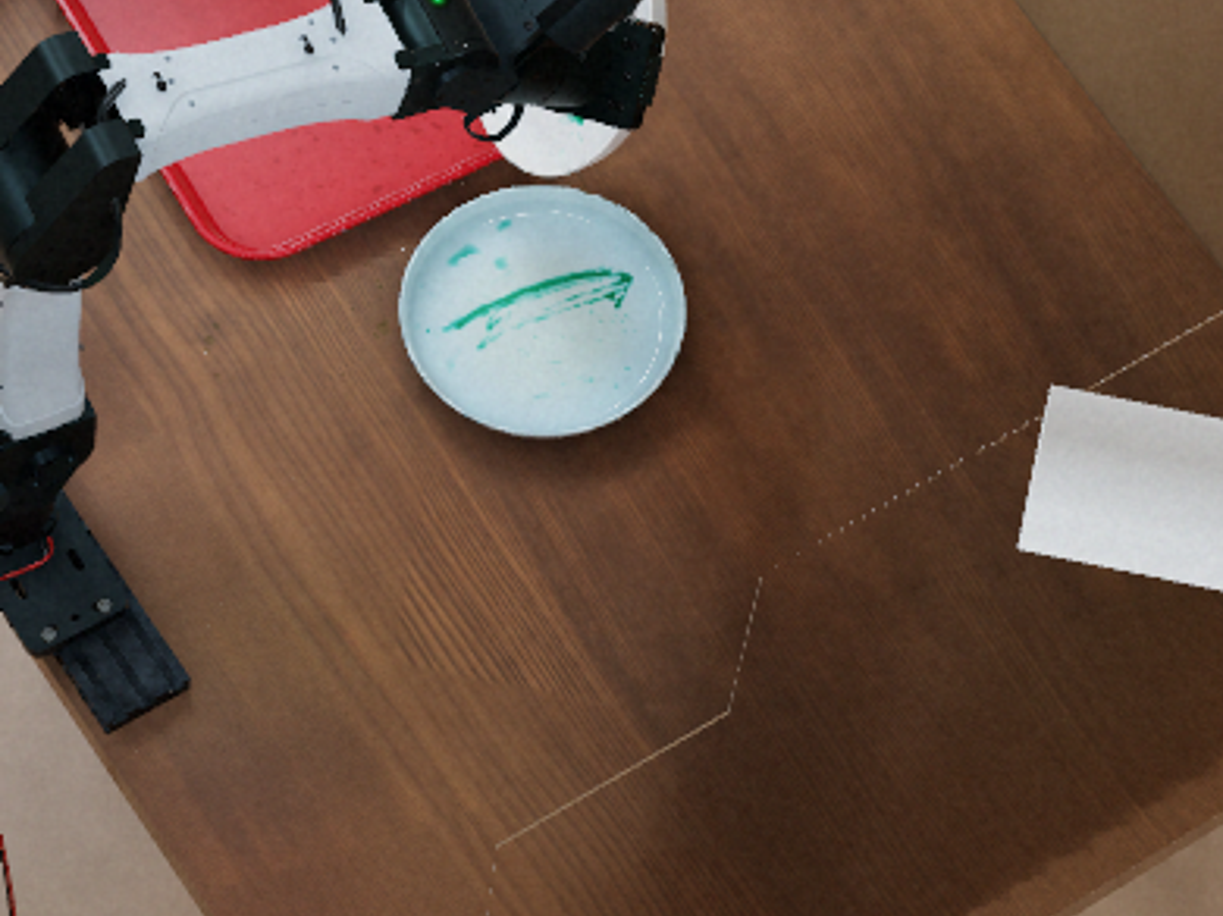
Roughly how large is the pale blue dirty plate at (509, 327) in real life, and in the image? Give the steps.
Actual size ≈ 18.6 cm
Opposite edges: (399, 312), (686, 312)
Size in the image = 686 - 399 = 287 px
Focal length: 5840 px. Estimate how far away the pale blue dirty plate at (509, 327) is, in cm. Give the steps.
Depth = focal length × actual size / size in the image = 5840 × 18.6 / 287 = 378.5 cm
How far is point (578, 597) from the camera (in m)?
3.72
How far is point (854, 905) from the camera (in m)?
3.64
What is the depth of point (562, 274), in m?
3.83
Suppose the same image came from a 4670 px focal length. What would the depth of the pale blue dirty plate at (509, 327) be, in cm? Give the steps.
Depth = focal length × actual size / size in the image = 4670 × 18.6 / 287 = 302.7 cm
